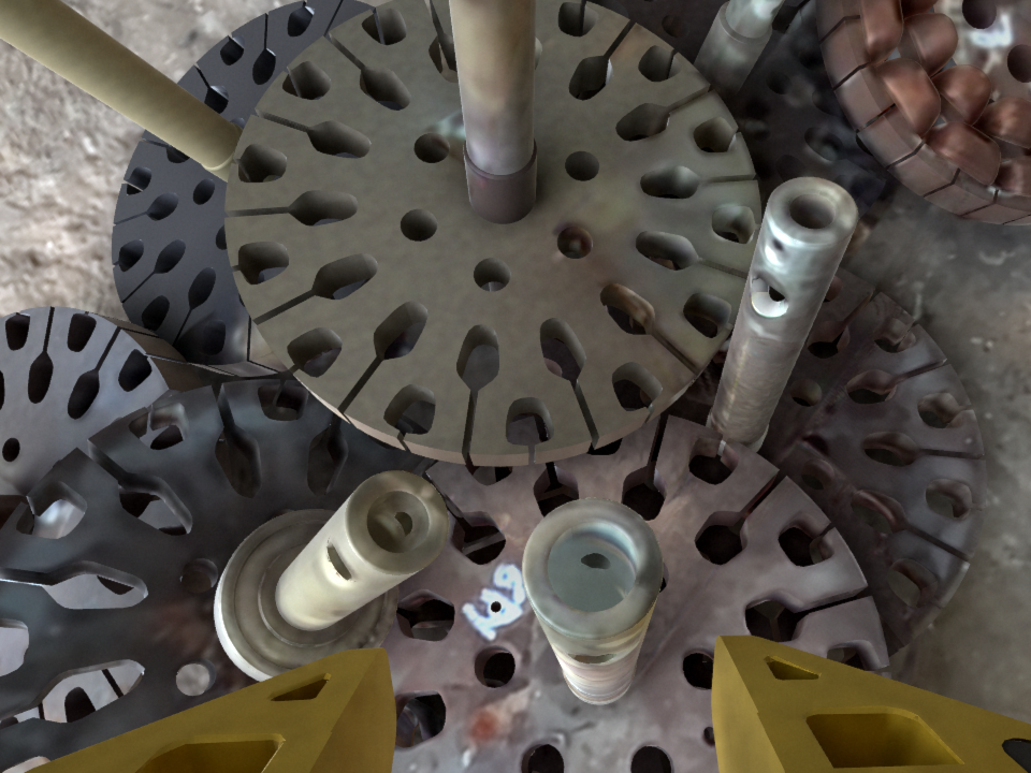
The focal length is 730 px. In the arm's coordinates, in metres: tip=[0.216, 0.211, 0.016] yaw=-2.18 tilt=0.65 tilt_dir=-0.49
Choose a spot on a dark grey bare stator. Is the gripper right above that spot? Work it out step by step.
Dark grey bare stator: pixel (339, 579)
Spot straight below the gripper: (561, 653)
Gap right in the picture ~ -0.036 m
Gap up in the picture ~ 0.010 m
Picture right, in the arm's axes = (cos(yaw), sin(yaw)) = (cos(-2.18), sin(-2.18)) = (-0.572, -0.820)
Picture up, in the arm's axes = (-sin(yaw), cos(yaw)) = (0.820, -0.572)
Move = gap right * picture right + gap up * picture up = -0.036 * (-0.572, -0.820) + 0.010 * (0.820, -0.572) = (0.029, 0.024) m
New position = tip + move = (0.216, 0.211) + (0.029, 0.024) = (0.245, 0.235) m
Length of the move = sqrt(0.029**2 + 0.024**2) = 0.038 m
Lined up (within 0.02 m)? 0.038 >= 0.02, so no
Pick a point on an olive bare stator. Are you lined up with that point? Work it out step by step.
Olive bare stator: pixel (470, 192)
Spot straight below the gripper: (561, 653)
Gap right in the picture ~ -0.027 m
Gap up in the picture ~ 0.102 m
Picture right, in the arm's axes = (cos(yaw), sin(yaw)) = (cos(-2.18), sin(-2.18)) = (-0.572, -0.820)
Picture up, in the arm's axes = (-sin(yaw), cos(yaw)) = (0.820, -0.572)
Move = gap right * picture right + gap up * picture up = -0.027 * (-0.572, -0.820) + 0.102 * (0.820, -0.572) = (0.099, -0.036) m
New position = tip + move = (0.216, 0.211) + (0.099, -0.036) = (0.315, 0.175) m
Length of the move = sqrt(0.099**2 + (-0.036)**2) = 0.105 m
Lined up (within 0.02 m)? 0.105 >= 0.02, so no
